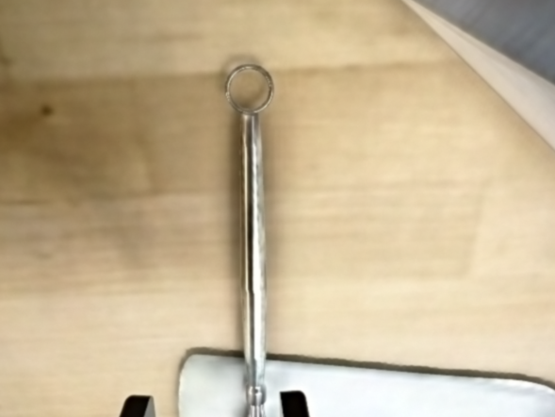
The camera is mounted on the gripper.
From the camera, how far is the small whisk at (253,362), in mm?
Around 173 mm

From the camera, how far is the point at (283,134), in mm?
Around 149 mm

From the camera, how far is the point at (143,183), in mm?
Around 154 mm

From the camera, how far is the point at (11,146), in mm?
Around 148 mm

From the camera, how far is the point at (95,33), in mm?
Around 136 mm

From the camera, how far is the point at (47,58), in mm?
Around 138 mm

